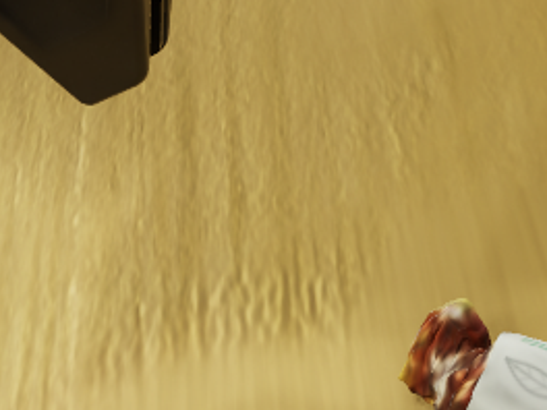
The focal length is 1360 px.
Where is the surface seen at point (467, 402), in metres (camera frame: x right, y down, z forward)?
(0.031, 0.031, 0.214)

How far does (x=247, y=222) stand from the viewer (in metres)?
0.275

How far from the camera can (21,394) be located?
25.4 cm

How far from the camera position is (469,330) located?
22.5 centimetres

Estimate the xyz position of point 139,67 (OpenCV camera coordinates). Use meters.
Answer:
(-0.018, -0.019, 0.183)

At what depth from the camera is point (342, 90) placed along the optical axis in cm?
30.2

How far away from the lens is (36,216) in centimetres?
29.3

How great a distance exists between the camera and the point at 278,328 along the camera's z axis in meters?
0.251

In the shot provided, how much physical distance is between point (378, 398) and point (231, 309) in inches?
1.51

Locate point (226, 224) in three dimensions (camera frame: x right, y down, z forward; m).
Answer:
(-0.009, 0.004, 0.276)

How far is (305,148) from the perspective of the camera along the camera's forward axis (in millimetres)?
289

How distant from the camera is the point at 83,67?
0.185m

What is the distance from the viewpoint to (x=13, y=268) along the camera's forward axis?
28.1 centimetres

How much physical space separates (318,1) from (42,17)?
159mm
